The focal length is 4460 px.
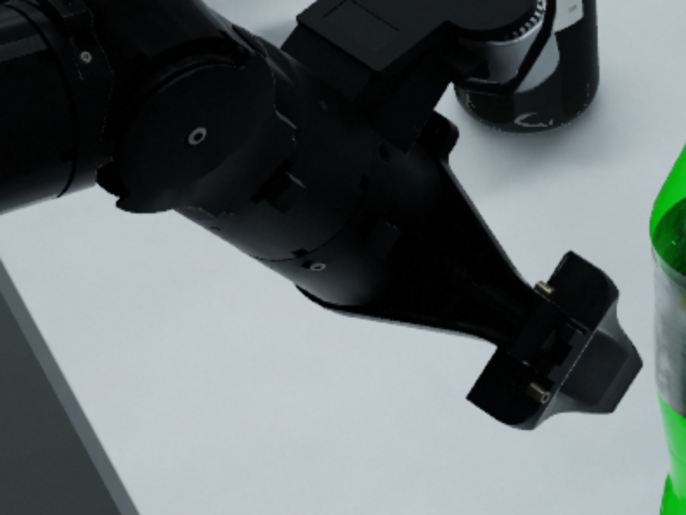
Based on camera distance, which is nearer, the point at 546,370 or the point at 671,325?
the point at 546,370

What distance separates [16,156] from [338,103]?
0.14 metres

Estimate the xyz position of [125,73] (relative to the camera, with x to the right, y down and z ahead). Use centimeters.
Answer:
(-6.0, -5.1, 123.9)

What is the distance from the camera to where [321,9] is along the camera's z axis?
1357mm

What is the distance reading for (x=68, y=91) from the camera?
1.24 meters

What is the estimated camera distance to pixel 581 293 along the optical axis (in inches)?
53.78

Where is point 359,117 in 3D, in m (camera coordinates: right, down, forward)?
(0.005, -0.042, 1.336)

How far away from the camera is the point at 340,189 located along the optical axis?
1.32m

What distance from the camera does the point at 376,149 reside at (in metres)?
1.34

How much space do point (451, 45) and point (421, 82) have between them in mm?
14

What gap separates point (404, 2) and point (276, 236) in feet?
0.28

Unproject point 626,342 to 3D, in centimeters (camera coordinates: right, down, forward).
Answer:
(8.9, 2.7, 140.8)

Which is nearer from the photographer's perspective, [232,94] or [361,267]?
[232,94]

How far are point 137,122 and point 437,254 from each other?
0.522 ft

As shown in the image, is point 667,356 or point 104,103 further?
point 667,356

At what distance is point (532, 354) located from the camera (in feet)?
4.44

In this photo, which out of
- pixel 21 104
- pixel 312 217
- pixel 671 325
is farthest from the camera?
pixel 671 325

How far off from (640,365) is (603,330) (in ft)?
0.16

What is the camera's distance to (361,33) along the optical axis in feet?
4.42

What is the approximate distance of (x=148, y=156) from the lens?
1.25 metres

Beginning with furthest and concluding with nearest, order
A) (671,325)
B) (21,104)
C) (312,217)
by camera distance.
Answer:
(671,325) > (312,217) > (21,104)

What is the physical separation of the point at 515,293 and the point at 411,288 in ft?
0.12

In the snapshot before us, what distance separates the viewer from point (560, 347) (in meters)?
1.36
